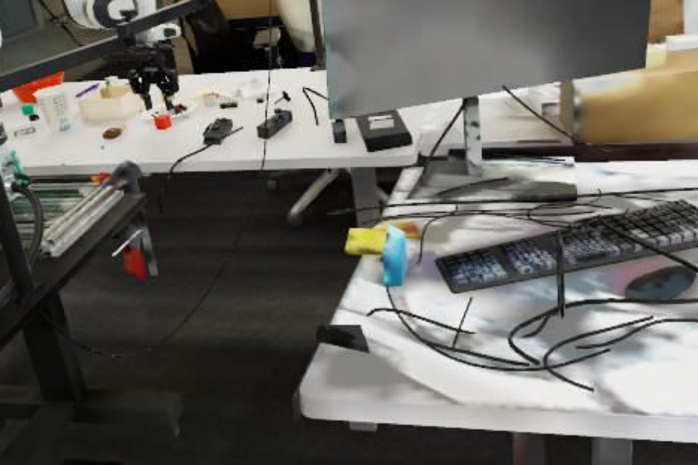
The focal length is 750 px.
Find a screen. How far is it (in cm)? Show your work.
Pixel: (437, 29)
Edges: (325, 46), (648, 26)
Size in the image = sqrt((648 - 325)^2 + (46 - 26)^2) = 324 px
Real size: about 55.6 cm
Distance from the camera = focal length * real size / size in the image = 750 * 55.6 / 324 = 128.7 cm
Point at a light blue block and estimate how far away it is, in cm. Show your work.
Pixel: (392, 252)
Edges: (395, 228), (395, 285)
Size in the image = 285 - 228 = 57 px
Real size: about 8.4 cm
Distance from the camera = focal length * real size / size in the image = 750 * 8.4 / 57 = 110.5 cm
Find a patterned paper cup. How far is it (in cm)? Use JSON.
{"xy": [48, 97], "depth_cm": 192.3}
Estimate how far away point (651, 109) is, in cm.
142.3
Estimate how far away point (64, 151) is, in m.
1.837
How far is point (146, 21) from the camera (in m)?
1.381
